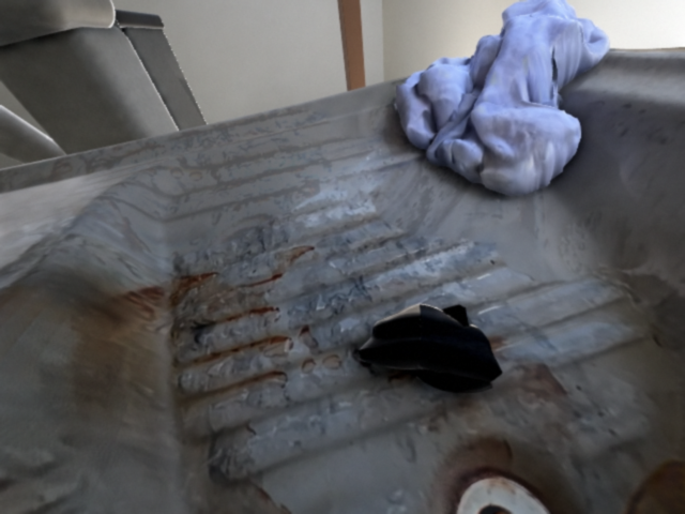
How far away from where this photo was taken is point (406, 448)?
16.0cm

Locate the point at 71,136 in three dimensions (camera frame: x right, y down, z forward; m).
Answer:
(-0.422, -0.187, 0.368)

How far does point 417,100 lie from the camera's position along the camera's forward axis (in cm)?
28.0

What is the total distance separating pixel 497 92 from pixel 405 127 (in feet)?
0.313

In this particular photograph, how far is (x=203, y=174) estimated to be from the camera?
0.979 feet

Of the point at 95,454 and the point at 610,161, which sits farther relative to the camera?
the point at 610,161

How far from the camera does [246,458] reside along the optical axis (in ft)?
0.552

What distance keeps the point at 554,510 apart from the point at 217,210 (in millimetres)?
380

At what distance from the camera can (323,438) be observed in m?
0.167

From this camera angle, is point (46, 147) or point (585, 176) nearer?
point (585, 176)

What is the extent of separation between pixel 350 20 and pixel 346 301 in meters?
1.728

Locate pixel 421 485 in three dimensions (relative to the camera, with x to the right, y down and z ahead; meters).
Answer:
(0.051, 0.147, 0.152)

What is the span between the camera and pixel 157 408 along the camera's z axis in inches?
7.20

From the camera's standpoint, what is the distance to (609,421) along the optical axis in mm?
156

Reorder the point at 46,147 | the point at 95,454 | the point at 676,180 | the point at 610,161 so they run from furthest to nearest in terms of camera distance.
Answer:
1. the point at 46,147
2. the point at 610,161
3. the point at 676,180
4. the point at 95,454

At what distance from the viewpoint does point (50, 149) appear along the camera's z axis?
0.456 m

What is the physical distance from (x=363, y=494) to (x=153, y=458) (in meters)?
0.147
